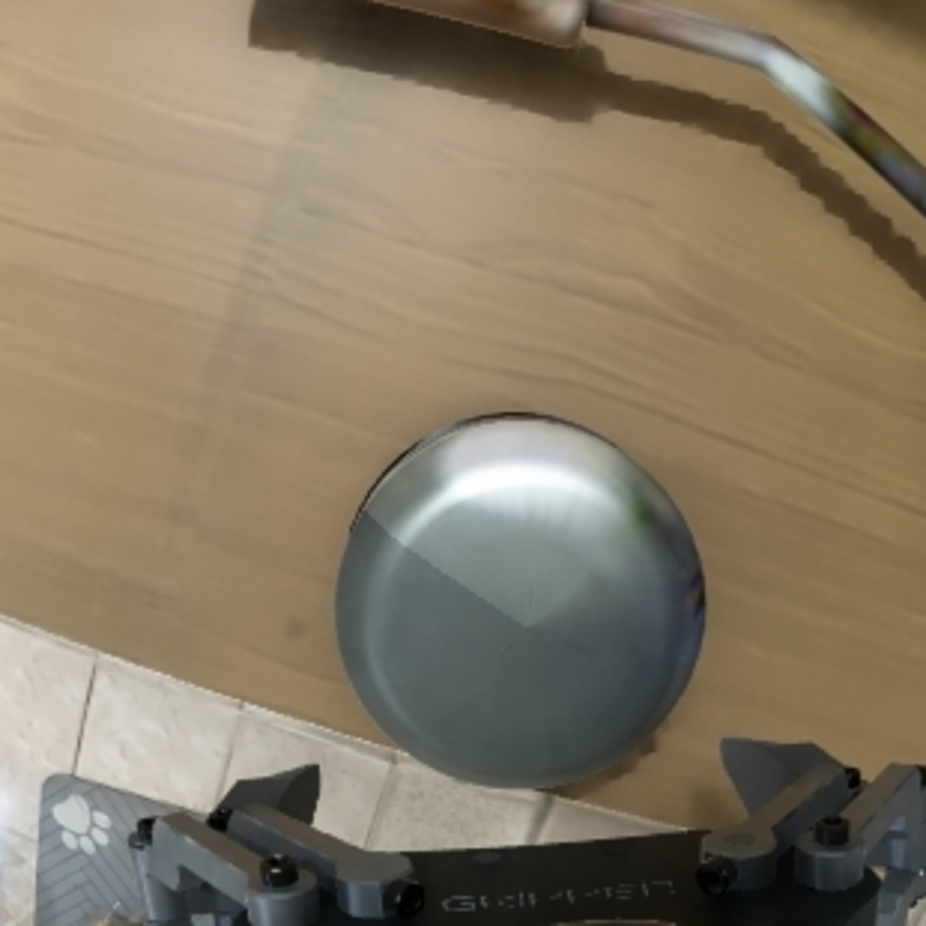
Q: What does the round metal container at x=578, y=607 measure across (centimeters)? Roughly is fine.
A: 11
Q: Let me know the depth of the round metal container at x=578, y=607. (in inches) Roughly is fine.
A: 10
